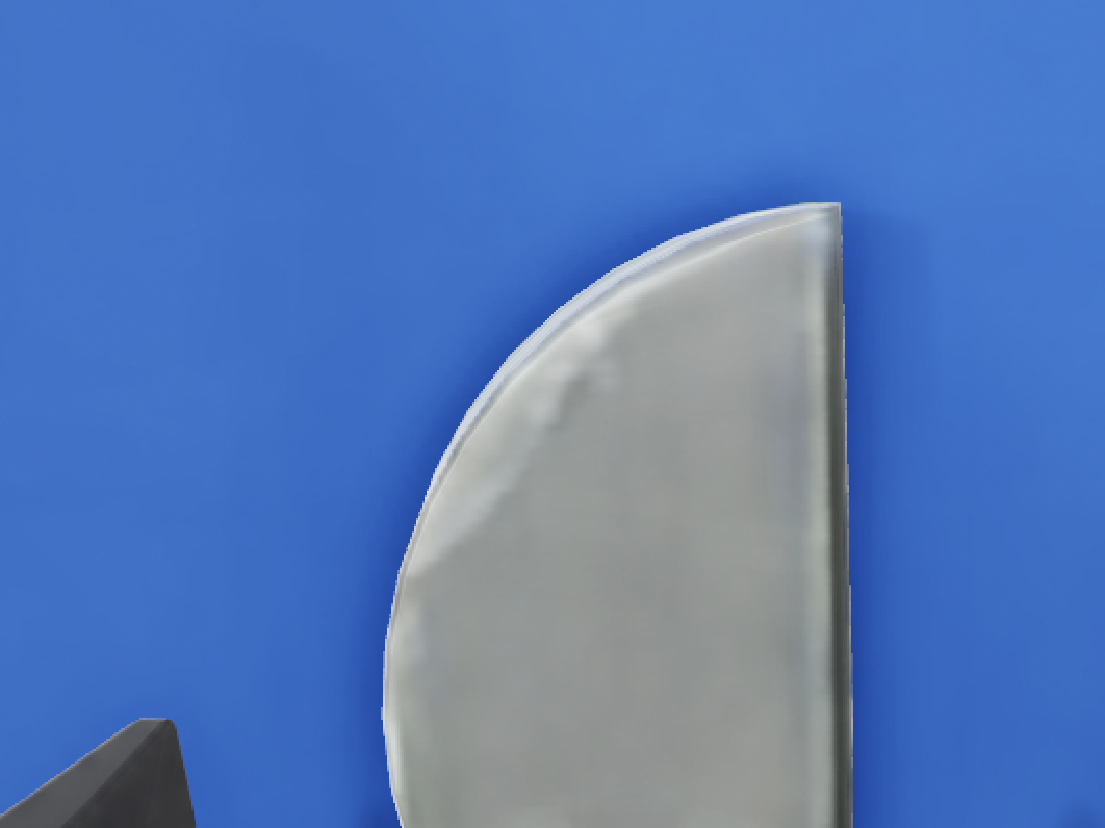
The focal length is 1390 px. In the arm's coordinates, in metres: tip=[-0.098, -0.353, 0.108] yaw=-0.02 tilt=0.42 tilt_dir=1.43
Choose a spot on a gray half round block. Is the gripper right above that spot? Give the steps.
Gray half round block: pixel (658, 579)
Going straight down, the gripper lands at: (637, 666)
Gap right in the image ≈ 0.002 m
Gap up in the image ≈ 0.010 m
Image right, in the arm's axes = (cos(yaw), sin(yaw)) = (cos(-0.02), sin(-0.02)) = (1.000, -0.020)
Image up, in the arm's axes = (-sin(yaw), cos(yaw)) = (0.020, 1.000)
Move = gap right · image right + gap up · image up = 0.002 · (1.000, -0.020) + 0.010 · (0.020, 1.000) = (0.002, 0.010) m
Target = tip + move = (-0.098, -0.353) + (0.002, 0.010) = (-0.096, -0.343) m
Distance to move = √(0.002² + 0.010²) = 0.010 m
Lined up (within 0.02 m)? 0.010 < 0.02, so yes
